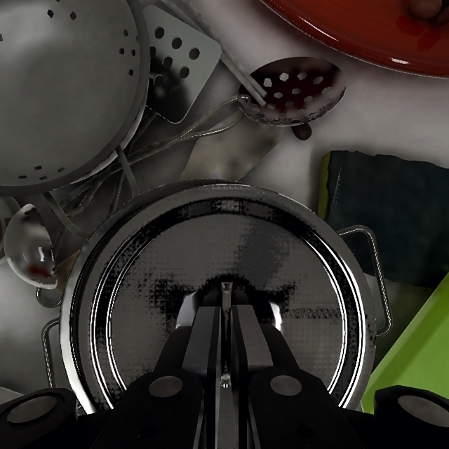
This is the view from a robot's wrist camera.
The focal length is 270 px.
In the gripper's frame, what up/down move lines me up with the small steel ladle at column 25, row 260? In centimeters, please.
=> 2.0cm up.
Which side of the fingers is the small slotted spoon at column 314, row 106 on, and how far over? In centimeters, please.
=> 3.9cm right.
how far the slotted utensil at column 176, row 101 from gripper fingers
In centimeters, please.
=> 10.1cm.
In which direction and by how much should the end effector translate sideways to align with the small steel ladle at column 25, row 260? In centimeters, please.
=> 7.7cm left.
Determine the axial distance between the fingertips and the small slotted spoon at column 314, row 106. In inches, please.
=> 1.4in.
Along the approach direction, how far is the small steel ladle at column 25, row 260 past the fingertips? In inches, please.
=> 0.7in.
